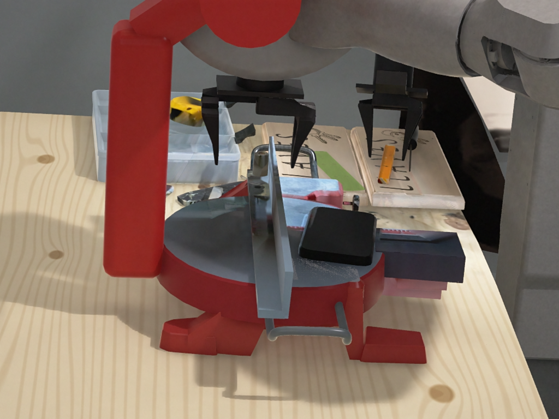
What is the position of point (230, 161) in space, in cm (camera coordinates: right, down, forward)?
(-6.9, -6.7, 270.3)

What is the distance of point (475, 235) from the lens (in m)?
3.453

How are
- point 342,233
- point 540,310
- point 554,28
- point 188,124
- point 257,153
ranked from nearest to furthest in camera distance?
point 554,28, point 342,233, point 257,153, point 540,310, point 188,124

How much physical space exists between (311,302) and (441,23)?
356 mm

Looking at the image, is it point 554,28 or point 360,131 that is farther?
point 360,131

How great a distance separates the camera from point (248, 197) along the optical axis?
7.922 feet

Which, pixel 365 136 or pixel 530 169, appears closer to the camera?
pixel 530 169

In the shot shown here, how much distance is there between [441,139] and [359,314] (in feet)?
4.056

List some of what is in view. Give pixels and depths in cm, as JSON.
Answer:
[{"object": "black rounded-square block", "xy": [355, 235], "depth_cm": 228.8}, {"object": "red mitre saw", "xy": [225, 267], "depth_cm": 220.0}, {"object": "orange carpenter pencil", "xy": [384, 169], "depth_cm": 273.7}]

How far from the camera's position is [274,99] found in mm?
2274

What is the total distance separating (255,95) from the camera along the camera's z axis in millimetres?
2269

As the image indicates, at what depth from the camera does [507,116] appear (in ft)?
11.117

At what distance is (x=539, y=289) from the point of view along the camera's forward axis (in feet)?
8.559

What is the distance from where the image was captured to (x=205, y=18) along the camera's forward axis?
6.452 feet

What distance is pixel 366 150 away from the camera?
111.63 inches

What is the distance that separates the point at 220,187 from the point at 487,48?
0.728 metres

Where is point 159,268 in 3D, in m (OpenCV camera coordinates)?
(-0.140, 0.069, 2.249)

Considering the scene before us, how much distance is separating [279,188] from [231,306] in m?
0.189
